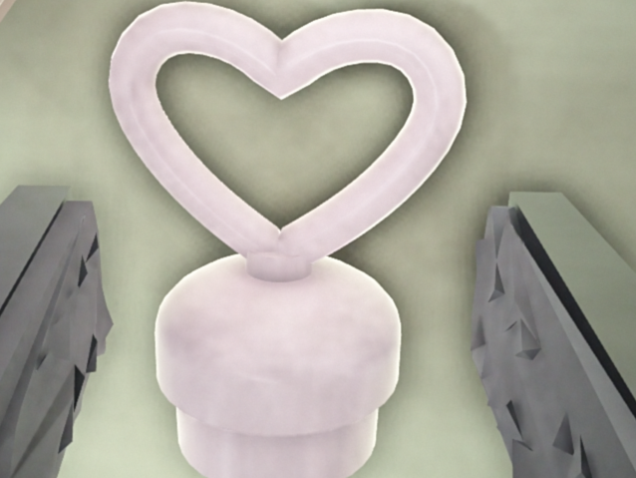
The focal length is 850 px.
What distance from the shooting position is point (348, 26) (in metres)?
0.065

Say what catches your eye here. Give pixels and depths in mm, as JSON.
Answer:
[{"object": "pink heart cap", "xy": [278, 325], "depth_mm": 68}]

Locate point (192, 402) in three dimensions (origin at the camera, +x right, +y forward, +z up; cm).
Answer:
(-1.0, 7.0, -1.3)

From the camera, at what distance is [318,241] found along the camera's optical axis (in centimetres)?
7.1

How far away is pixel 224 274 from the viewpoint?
0.243 feet

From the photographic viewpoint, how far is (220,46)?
6.7cm

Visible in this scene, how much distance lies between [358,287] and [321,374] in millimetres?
10

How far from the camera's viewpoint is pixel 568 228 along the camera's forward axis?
2.60 inches

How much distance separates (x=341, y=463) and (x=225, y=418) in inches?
0.47

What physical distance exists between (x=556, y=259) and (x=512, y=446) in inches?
0.53

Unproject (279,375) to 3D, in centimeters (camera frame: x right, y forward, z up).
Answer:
(-0.3, 6.6, -1.1)

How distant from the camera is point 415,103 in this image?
0.067 m

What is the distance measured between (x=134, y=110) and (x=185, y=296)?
0.054 feet

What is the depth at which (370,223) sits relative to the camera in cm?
7.0

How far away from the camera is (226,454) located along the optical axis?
0.235ft
